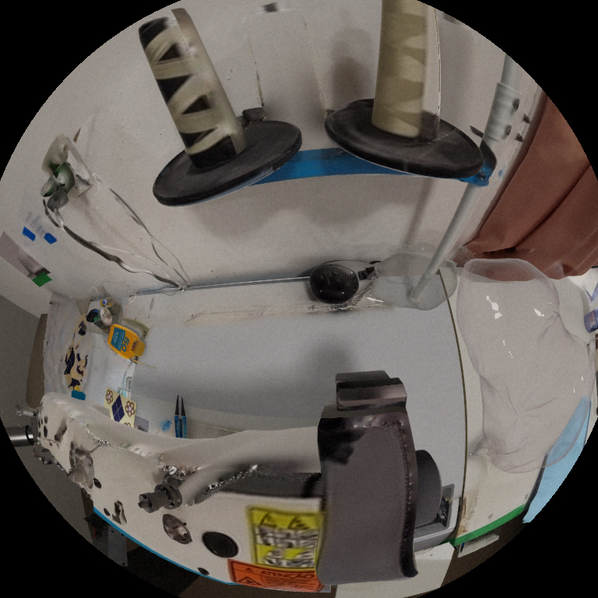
Could you tell me how far apart the beige thread cone @ <402, 101> and the large translucent plastic bag @ <504, 305> really are?
A. 36.4 cm B. 14.0 cm C. 58.7 cm D. 22.5 cm
D

If I drew a straight line from the point at <428, 266> to the point at <309, 538>, how long would it be?
A. 32.1 cm B. 66.7 cm C. 138.4 cm
A

Where along the depth axis is the point at <225, 471>, counting from the camera?
A. 10.8 cm B. 4.3 cm C. 6.8 cm
A

